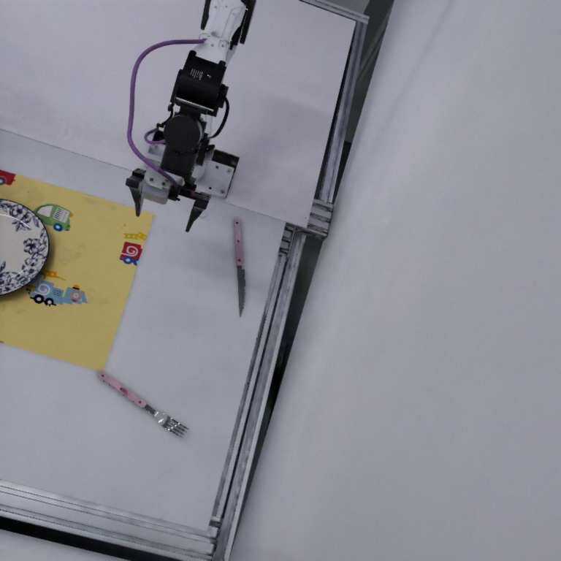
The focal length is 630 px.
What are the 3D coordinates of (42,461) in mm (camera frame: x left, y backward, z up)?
(445, -1174, -339)

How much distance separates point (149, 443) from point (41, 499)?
0.22 metres

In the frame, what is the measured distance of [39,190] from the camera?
53.50 inches

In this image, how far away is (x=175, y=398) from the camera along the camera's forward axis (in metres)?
1.27

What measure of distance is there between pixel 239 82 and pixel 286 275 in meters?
0.51

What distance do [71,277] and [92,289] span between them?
50 millimetres

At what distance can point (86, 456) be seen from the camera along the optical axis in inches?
47.03

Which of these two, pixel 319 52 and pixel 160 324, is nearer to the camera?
pixel 160 324

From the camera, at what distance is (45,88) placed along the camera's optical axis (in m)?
1.45

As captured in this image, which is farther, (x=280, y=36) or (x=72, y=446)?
(x=280, y=36)

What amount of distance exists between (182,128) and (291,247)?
569mm

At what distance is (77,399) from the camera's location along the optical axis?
122.7 cm

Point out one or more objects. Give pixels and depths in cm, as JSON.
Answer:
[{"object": "pink handled utensil", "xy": [164, 418], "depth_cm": 125.1}]

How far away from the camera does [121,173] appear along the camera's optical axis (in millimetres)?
1420

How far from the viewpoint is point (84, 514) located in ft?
3.84

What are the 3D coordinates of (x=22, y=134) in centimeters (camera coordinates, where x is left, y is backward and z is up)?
(57.4, -139.4, 32.4)

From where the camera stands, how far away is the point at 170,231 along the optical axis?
1.40 metres

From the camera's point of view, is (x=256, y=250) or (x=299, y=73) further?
(x=299, y=73)
